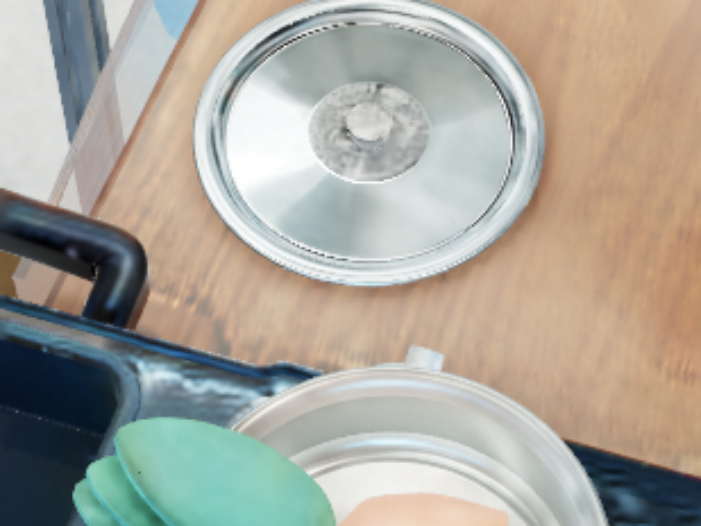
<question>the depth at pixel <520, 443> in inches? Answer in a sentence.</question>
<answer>The distance between the lens and pixel <520, 443> is 21.4 inches.</answer>
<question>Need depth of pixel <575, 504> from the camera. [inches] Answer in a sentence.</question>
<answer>Pixel <575, 504> is at a depth of 21.0 inches.</answer>
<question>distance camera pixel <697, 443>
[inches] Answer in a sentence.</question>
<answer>The range from the camera to pixel <697, 443> is 24.7 inches.</answer>
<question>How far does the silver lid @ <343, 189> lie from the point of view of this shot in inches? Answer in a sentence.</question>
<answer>The silver lid @ <343, 189> lies at roughly 26.1 inches from the camera.</answer>
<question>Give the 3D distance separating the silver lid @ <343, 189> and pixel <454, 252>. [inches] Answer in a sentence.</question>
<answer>A string stretched from the silver lid @ <343, 189> to pixel <454, 252> would measure 1.5 inches.</answer>
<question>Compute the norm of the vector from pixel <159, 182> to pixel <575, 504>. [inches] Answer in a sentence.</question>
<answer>The direct distance between pixel <159, 182> and pixel <575, 504> works out to 7.4 inches.</answer>
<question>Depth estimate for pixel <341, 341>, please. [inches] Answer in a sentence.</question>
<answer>The camera sees pixel <341, 341> at a depth of 25.3 inches.</answer>
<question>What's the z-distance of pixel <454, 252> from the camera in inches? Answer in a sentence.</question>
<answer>The depth of pixel <454, 252> is 25.7 inches.</answer>
